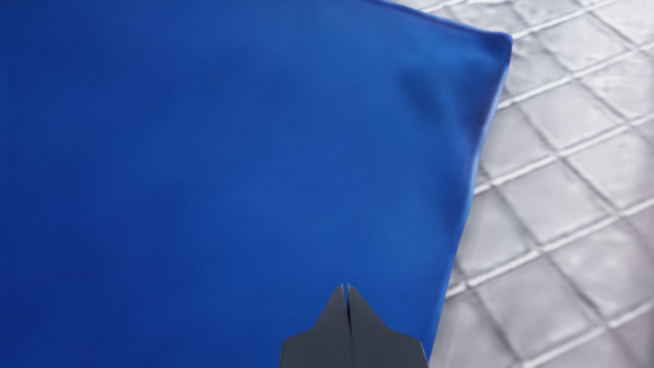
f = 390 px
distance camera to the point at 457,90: 189 mm.
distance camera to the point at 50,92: 195 mm.
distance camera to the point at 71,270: 161 mm.
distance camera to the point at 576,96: 200 mm.
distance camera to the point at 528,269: 167 mm.
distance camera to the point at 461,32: 210 mm.
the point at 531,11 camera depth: 222 mm.
